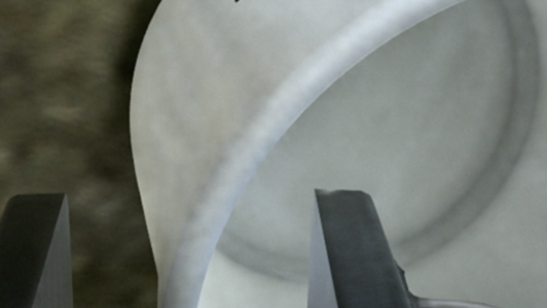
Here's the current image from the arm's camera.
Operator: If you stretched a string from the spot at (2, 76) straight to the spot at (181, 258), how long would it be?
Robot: 9.2 cm
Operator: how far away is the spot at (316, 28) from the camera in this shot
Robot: 12.8 cm
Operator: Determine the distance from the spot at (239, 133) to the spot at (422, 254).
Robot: 11.4 cm
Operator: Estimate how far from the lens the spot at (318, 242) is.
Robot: 13.0 cm
